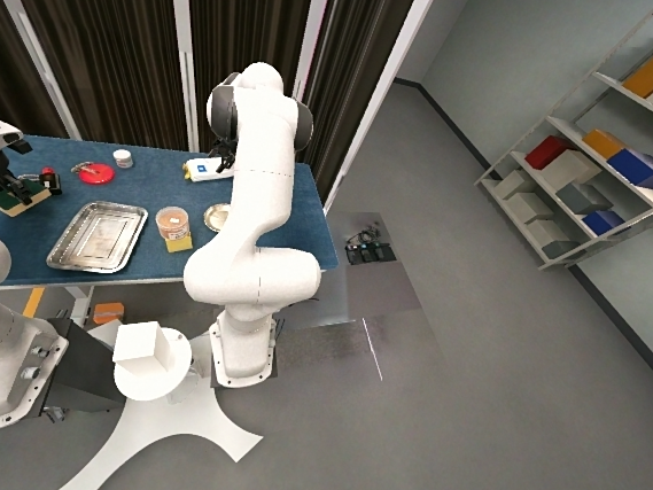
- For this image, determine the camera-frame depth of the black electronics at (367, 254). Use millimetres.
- 2061 mm
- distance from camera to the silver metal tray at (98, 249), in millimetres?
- 744 mm
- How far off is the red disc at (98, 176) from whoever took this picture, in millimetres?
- 859 mm
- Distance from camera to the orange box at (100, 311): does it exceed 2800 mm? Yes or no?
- no
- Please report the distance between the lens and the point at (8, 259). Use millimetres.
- 389 mm
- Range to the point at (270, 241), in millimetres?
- 963 mm
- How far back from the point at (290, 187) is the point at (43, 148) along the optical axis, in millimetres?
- 389 mm
